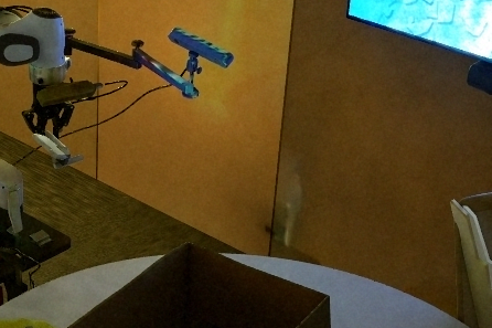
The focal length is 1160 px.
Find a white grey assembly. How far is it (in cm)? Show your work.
Position in the image: (47, 139)
Endpoints: (32, 135), (71, 163)
Span in the image = sqrt((71 - 32)^2 + (163 - 135)^2) = 48 px
Actual span ≈ 12.0 cm
Distance from the camera = focal length * actual span / span in the image = 1160 * 12.0 / 48 = 290.0 cm
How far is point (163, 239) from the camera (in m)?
4.38
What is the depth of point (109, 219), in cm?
450.1
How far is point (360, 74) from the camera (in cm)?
367.4
